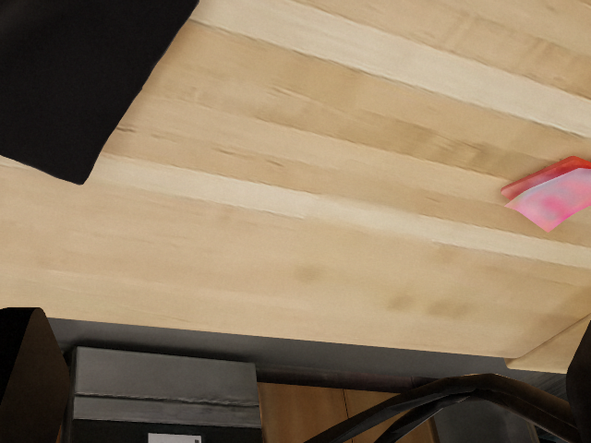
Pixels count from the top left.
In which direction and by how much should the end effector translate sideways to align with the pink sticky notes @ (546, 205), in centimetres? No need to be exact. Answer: right by 18 centimetres
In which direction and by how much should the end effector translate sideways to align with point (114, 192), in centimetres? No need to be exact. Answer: left by 11 centimetres
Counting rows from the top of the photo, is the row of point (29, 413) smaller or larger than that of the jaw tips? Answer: larger
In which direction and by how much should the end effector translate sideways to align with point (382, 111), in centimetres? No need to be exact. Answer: right by 5 centimetres
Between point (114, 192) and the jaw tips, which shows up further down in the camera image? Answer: the jaw tips
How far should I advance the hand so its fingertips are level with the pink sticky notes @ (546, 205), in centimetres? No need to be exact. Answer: 29 centimetres
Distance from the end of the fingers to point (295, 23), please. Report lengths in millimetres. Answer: 245 millimetres
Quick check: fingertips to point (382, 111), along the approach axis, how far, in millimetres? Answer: 255 millimetres
